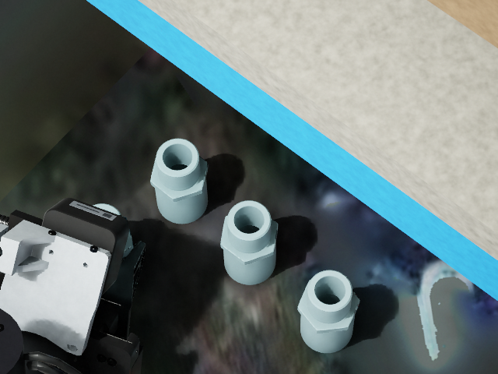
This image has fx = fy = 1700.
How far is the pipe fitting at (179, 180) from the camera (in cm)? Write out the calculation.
Real size ≈ 3.3 cm
Endpoints: (150, 180), (206, 181)
Size in the image = √((206 − 150)² + (181 − 180)²) = 56 px
Depth = focal length × real size / size in the image = 1700 × 3.3 / 56 = 100.2 cm
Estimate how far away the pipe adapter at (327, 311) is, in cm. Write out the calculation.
Real size ≈ 3.2 cm
Endpoints: (298, 305), (354, 317)
Size in the image = √((354 − 298)² + (317 − 305)²) = 57 px
Depth = focal length × real size / size in the image = 1700 × 3.2 / 57 = 95.4 cm
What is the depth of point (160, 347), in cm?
100.0
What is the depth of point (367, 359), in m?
0.996
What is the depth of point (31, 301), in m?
0.902
